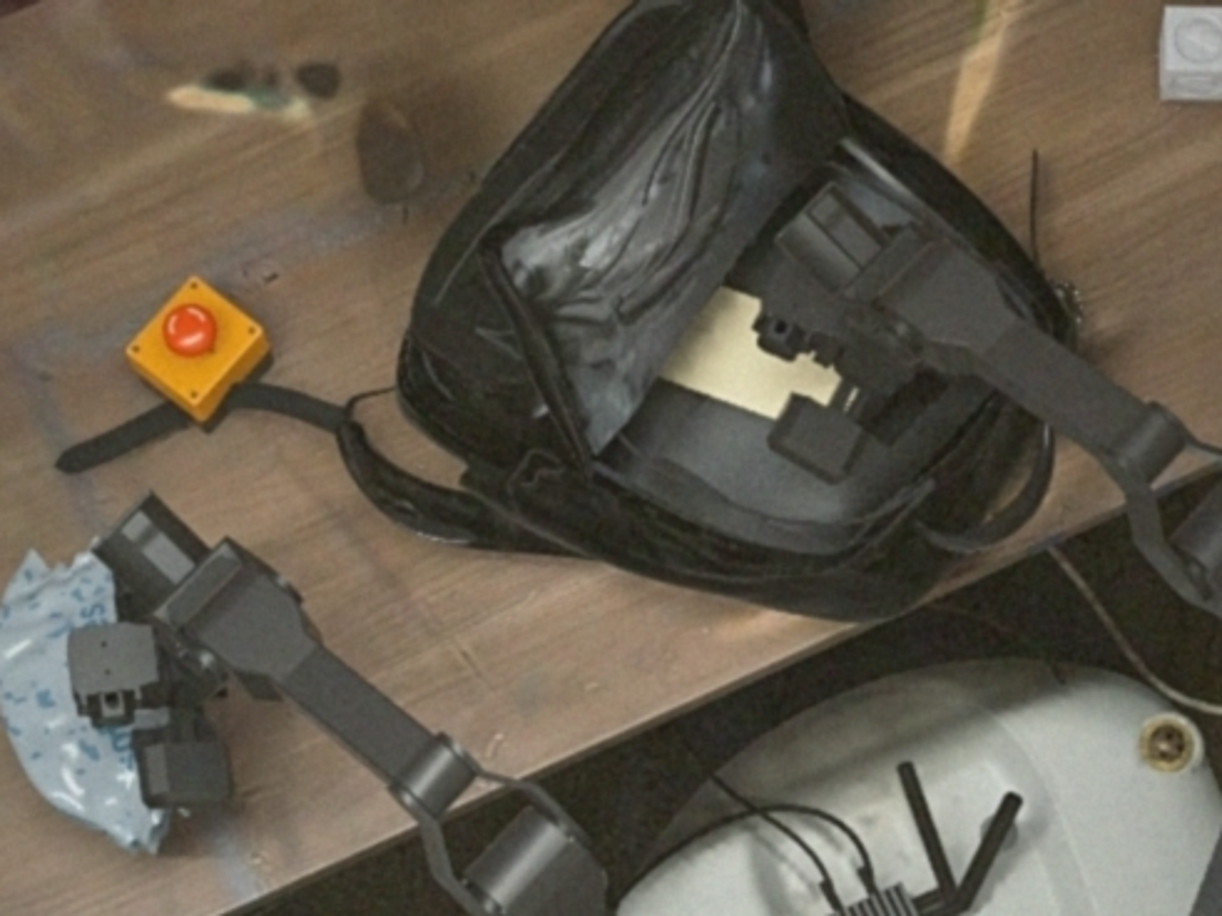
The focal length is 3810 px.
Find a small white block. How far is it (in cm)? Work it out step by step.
Position in the image: (1198, 43)
Edges: (1198, 8), (1198, 98)
Apparent span = 98 - 8 = 90 px
Real span: about 6.9 cm
Depth = focal length * real span / apparent span = 3810 * 6.9 / 90 = 292.1 cm
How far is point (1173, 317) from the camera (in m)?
2.842
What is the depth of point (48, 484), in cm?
283.2
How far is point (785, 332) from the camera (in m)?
2.607
